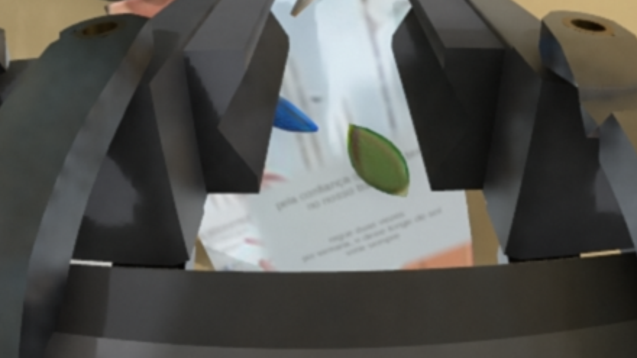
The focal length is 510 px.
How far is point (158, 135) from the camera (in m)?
0.05
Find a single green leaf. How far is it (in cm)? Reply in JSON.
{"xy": [366, 161], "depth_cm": 16.7}
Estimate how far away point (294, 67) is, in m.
0.16
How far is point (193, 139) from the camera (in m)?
0.06
